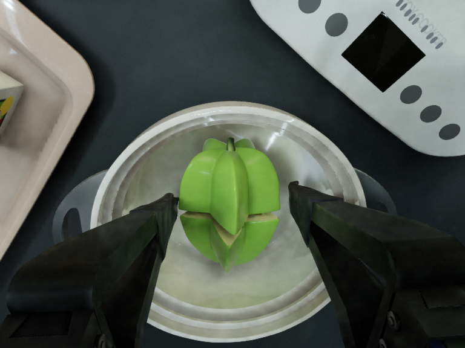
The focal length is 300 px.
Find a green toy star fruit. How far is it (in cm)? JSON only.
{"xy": [220, 190], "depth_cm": 12.9}
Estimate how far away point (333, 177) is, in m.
0.129
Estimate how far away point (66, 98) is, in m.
0.146
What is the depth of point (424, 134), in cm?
14.5
